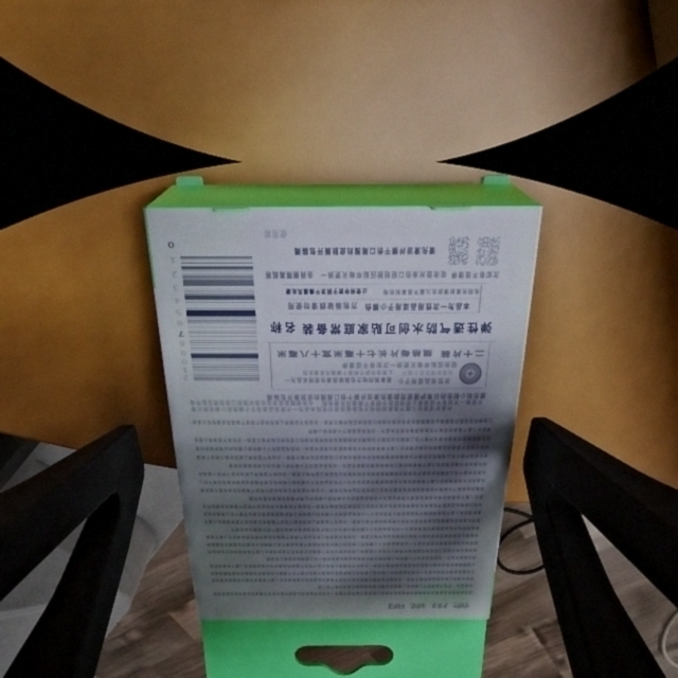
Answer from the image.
Checking: how far is point 173,103 from my camera right now? Tell me briefly. -> Its depth is about 0.120m.
Which has the lower depth value, point 227,333 or point 79,345? Tell me briefly. -> Going with point 227,333.
How far apart, point to point, are point 227,333 and point 173,103? Tell me briefly. -> ~0.047m
Using depth, how far is point 88,209 from point 271,536? Tell me briefly. -> Somewhere around 0.082m.
What depth would a depth sensor at the camera report for point 272,550? Tell me briefly. -> Maybe 0.139m.
Give me the range from the camera to point 88,209. Tell me briefly. -> Estimated at 0.128m.
What is the distance between point 79,345 and point 581,372, measured point to point? Tell me briefly. -> Close to 0.118m.
